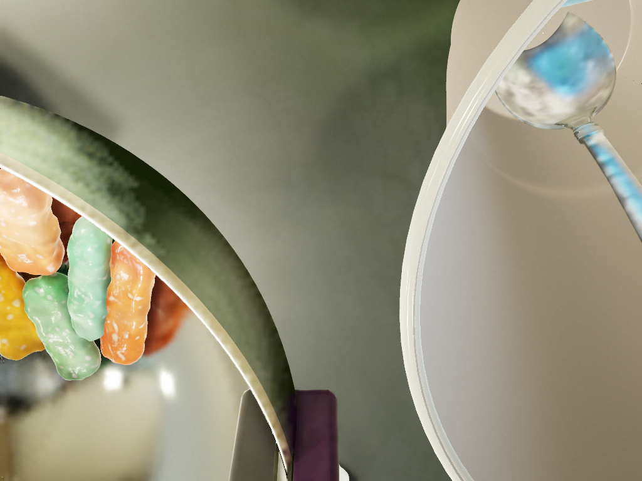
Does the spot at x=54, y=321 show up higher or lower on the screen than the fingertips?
higher
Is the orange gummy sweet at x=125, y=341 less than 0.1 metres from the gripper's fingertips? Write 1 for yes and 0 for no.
1
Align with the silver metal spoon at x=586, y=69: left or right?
right
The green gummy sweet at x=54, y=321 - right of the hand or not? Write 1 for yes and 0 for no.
0
